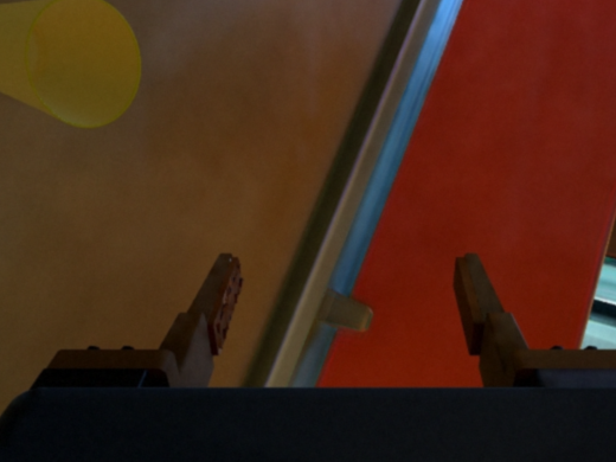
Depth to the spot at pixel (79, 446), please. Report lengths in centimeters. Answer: 10.3 cm
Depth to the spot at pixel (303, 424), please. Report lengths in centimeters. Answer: 10.3 cm
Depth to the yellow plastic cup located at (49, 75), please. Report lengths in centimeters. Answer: 41.2 cm
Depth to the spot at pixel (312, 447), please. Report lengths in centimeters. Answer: 9.9 cm
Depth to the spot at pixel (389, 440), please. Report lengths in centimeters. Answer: 9.9 cm
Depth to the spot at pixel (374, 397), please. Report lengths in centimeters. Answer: 10.8 cm
